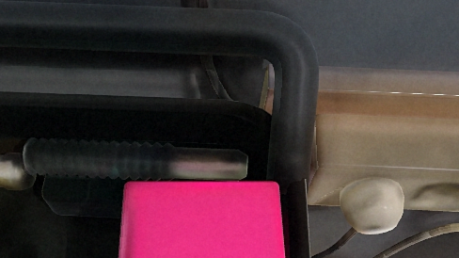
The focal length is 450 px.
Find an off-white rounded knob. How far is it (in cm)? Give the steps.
Pixel: (364, 196)
Edges: (371, 177), (371, 234)
Size in the image = 234 - 177 = 57 px
True size ≈ 3.7 cm
Distance from the camera = focal length × true size / size in the image = 450 × 3.7 / 57 = 29.2 cm
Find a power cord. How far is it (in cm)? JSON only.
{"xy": [398, 248], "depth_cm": 34.4}
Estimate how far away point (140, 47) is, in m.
0.228
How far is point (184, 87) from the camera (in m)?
0.298
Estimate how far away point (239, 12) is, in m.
0.222
